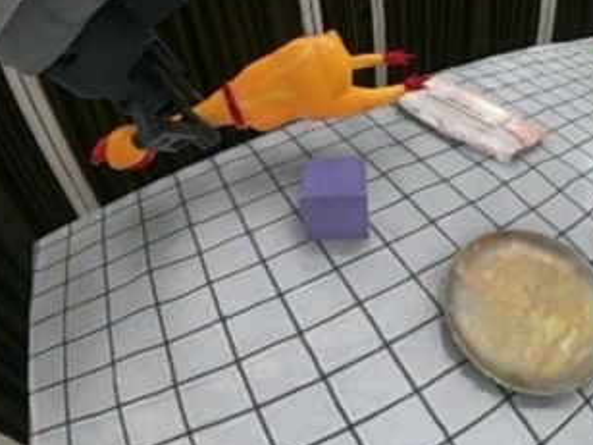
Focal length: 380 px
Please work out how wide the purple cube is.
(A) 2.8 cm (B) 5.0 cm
B

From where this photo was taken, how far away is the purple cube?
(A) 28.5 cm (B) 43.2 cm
A

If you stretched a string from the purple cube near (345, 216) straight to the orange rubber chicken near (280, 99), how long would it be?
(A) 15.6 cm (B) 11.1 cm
B

